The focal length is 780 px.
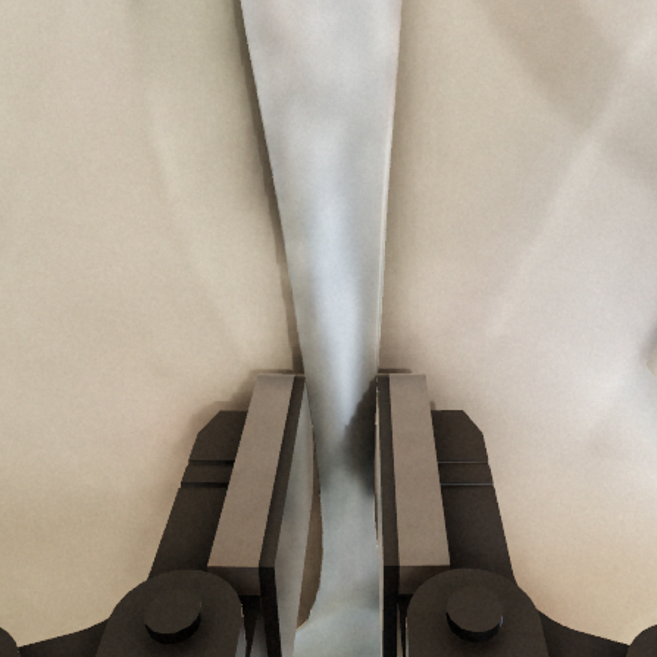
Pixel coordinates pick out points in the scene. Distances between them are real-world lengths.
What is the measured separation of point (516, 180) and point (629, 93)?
0.057 feet

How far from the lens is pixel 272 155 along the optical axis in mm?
92

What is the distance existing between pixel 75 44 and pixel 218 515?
2.26 inches

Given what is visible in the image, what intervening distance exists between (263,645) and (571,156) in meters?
0.069

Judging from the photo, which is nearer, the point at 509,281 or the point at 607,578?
the point at 509,281

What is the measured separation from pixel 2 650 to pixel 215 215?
0.056m

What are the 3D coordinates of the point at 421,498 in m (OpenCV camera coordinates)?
(0.010, 0.019, 0.085)

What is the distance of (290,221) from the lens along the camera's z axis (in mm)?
96

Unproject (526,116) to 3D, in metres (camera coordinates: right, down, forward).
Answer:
(0.025, -0.027, 0.096)

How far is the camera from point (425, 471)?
89mm

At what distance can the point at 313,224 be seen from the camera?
9.7 centimetres

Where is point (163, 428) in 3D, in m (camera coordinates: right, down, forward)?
(-0.025, 0.015, 0.121)

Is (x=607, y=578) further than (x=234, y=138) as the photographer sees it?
Yes

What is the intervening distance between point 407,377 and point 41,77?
59 millimetres

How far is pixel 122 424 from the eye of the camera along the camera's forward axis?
0.121 meters

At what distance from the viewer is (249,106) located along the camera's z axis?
3.80 inches

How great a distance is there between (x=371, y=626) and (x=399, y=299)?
6.0 cm

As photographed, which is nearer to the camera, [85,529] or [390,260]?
[390,260]

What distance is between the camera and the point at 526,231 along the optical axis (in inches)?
4.10

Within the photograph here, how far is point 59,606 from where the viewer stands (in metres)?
0.140

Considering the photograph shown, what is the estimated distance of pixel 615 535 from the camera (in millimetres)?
131
